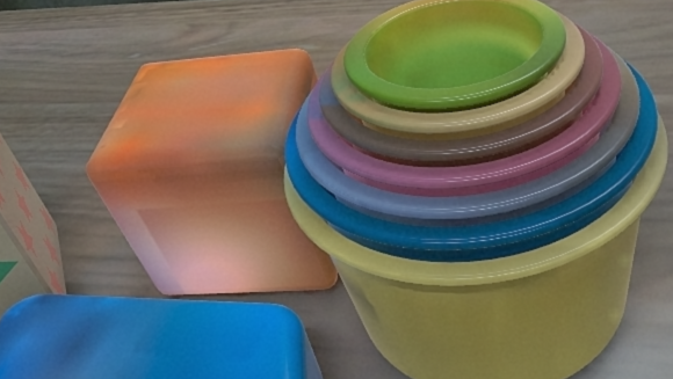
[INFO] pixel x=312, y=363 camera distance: 19 cm
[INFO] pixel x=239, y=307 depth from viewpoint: 19 cm
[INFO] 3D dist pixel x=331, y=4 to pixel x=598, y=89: 24 cm
